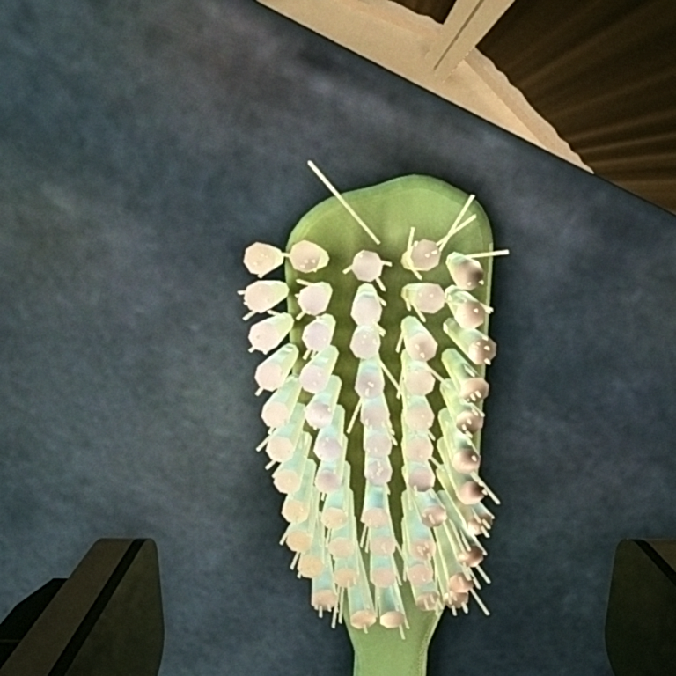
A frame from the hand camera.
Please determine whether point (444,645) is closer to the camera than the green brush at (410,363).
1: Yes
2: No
2: No
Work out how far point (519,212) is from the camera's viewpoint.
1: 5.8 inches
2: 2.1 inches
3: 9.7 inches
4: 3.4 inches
4: 3.4 inches
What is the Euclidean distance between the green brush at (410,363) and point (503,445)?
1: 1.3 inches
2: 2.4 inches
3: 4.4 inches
1: 1.3 inches
